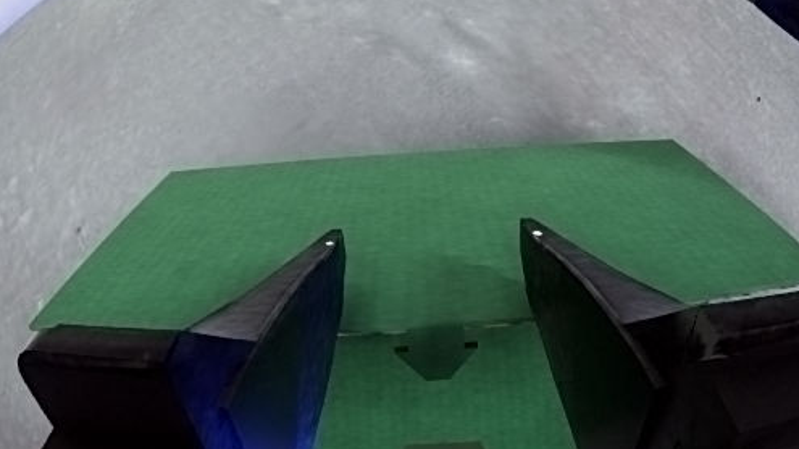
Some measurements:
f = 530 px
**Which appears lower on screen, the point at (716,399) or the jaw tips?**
The point at (716,399).

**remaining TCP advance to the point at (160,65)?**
About 26.7 centimeters.

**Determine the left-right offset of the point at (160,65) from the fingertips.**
Left by 20.7 centimeters.

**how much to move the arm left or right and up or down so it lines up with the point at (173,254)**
Left by 8.7 centimeters, then down by 1.9 centimeters.

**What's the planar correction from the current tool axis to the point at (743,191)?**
Right by 21.9 centimeters, then down by 6.3 centimeters.

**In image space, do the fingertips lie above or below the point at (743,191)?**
Below.

